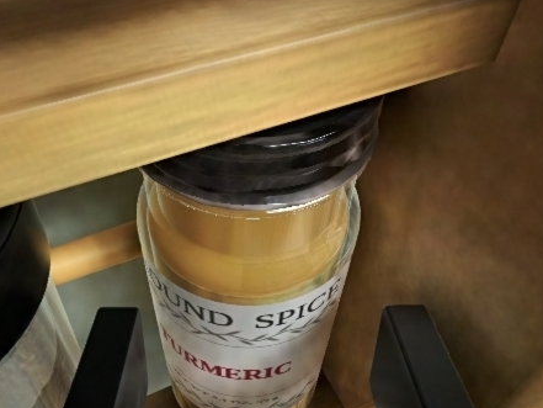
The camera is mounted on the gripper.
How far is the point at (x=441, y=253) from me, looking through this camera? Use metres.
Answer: It's 0.092 metres away.
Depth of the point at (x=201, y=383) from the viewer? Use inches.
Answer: It's about 4.8 inches away.
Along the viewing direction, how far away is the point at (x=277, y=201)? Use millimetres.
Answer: 75 millimetres, roughly.
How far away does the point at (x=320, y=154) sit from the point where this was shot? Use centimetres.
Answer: It's about 7.2 centimetres away.
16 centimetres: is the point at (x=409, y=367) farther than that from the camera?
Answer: nope
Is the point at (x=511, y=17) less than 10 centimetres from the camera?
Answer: yep
